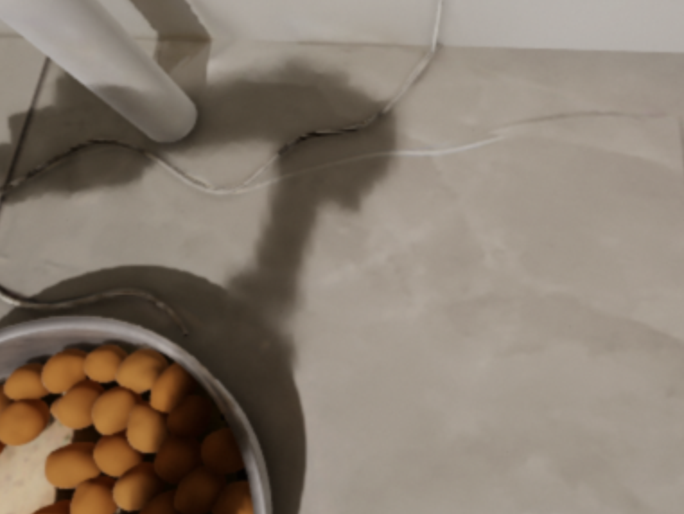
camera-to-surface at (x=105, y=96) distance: 13.7 in
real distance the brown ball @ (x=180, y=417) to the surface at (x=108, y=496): 2.5 in
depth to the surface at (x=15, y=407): 14.2 in
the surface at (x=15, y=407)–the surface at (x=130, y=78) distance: 8.9 in
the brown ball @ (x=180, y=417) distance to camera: 13.2 in
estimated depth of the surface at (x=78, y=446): 13.8 in
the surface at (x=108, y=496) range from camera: 13.4 in
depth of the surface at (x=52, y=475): 13.5 in
